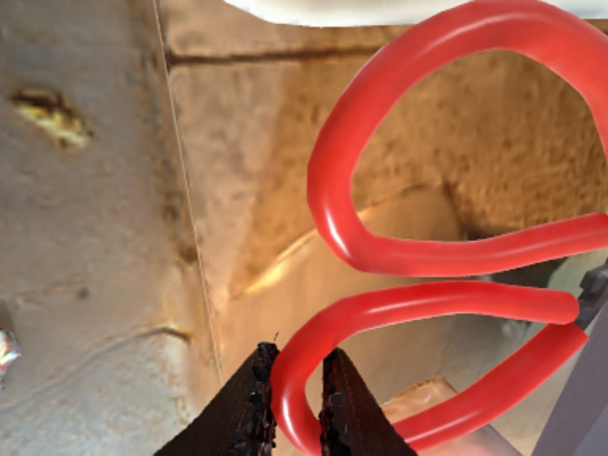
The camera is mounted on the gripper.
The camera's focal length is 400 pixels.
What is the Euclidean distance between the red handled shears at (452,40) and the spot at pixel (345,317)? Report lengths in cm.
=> 5.1 centimetres.
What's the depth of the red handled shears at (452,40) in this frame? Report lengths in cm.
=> 6.1 centimetres.
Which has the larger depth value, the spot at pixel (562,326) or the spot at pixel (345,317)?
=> The spot at pixel (562,326).
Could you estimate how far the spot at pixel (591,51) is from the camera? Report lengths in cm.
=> 7.2 centimetres.
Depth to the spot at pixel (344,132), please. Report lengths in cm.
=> 6.2 centimetres.
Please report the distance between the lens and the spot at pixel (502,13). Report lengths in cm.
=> 6.3 centimetres.
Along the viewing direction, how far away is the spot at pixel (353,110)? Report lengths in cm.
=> 6.1 centimetres.
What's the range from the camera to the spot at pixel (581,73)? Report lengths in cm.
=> 7.5 centimetres.
